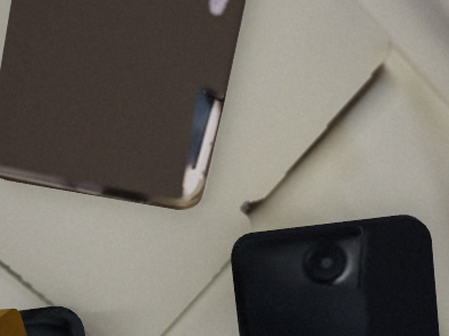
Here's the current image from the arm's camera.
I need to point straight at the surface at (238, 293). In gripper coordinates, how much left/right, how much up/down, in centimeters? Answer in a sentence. You'd move 0.2 centimeters left and 3.3 centimeters down.
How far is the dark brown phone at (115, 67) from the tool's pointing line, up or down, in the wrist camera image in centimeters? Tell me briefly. 4.1 centimeters up in the tool frame.
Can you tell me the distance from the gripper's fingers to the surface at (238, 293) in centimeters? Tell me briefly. 5.4 centimeters in a straight line.
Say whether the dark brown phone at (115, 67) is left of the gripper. Yes
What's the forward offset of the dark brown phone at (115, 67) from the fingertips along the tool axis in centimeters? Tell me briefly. Approximately 6.4 centimeters.
